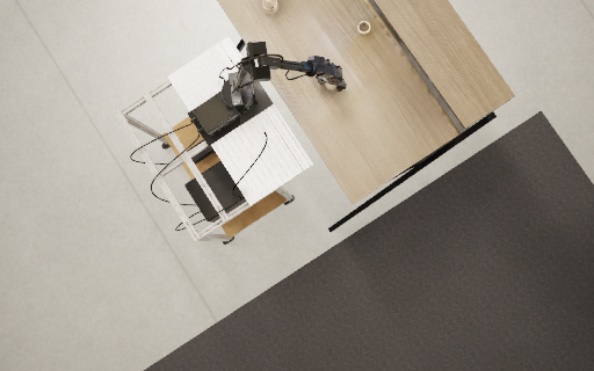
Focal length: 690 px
* **viewer distance to the surface at (463, 311) (meters):** 2.8
* **distance the surface at (339, 104) to the surface at (463, 311) (meters):** 1.1
* **sensor-to-surface at (562, 365) distance (meters):** 2.8
